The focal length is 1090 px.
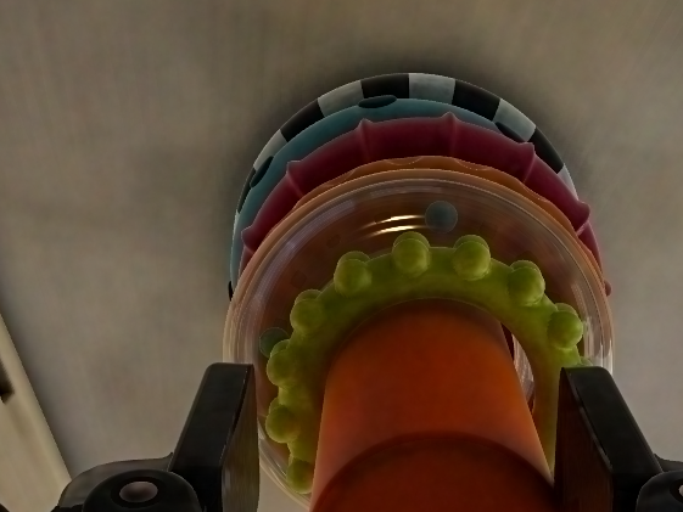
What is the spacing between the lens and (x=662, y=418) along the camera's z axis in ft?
1.18

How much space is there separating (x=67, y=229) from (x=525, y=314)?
186 mm

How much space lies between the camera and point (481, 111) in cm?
31.0

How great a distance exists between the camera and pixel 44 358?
361 mm

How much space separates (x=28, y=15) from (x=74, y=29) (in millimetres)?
14

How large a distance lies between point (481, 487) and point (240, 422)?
38mm

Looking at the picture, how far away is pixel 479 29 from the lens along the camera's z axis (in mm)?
328

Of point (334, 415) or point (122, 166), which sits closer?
point (334, 415)

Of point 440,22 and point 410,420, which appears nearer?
point 410,420

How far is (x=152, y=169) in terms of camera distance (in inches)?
13.51

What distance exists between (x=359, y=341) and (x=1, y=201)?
0.594 ft

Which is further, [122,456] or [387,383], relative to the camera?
[122,456]

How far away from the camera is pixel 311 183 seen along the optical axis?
0.26 metres

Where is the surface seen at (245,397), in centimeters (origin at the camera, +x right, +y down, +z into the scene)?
(-1.3, 1.9, 14.8)

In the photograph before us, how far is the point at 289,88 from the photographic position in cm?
33.5

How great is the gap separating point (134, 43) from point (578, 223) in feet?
0.49

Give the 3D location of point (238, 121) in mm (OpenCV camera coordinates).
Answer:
(-32, -42, 338)

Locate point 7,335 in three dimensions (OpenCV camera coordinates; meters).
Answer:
(-0.108, 0.026, 0.357)

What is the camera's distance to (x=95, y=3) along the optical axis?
0.33 meters

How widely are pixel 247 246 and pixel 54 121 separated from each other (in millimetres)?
104

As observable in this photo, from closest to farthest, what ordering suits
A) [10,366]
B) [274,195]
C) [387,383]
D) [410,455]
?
[410,455] → [387,383] → [274,195] → [10,366]

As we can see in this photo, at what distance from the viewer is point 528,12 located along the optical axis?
1.072 ft

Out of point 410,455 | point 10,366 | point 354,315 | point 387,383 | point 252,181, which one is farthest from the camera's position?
point 10,366
